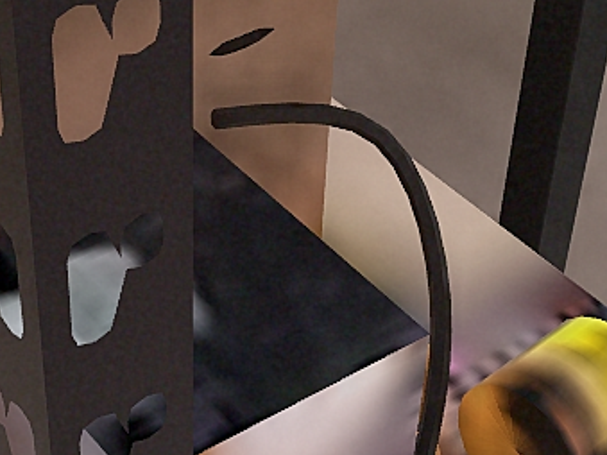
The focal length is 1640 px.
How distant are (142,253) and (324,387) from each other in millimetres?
76

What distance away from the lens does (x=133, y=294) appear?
324mm

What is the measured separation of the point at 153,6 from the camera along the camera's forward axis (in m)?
0.524

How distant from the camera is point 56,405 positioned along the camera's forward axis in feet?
1.073

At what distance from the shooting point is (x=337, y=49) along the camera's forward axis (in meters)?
1.588

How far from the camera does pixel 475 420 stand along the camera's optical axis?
0.545 meters

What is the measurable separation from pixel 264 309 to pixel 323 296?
1.8 cm

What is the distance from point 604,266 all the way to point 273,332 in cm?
93.1

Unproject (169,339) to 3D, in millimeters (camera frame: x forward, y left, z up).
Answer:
(339, 28, -23)

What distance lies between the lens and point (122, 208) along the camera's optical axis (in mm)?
308

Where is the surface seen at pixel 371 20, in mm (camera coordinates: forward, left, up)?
(1629, -67, 204)

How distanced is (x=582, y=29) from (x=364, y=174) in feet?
0.588

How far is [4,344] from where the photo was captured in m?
0.332

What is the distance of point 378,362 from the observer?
45.8 cm

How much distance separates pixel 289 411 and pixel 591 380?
12.9 centimetres

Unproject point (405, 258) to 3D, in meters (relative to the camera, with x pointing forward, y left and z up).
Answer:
(0.645, -0.040, -0.012)

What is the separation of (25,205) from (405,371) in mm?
199

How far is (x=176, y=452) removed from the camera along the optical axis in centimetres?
36.3
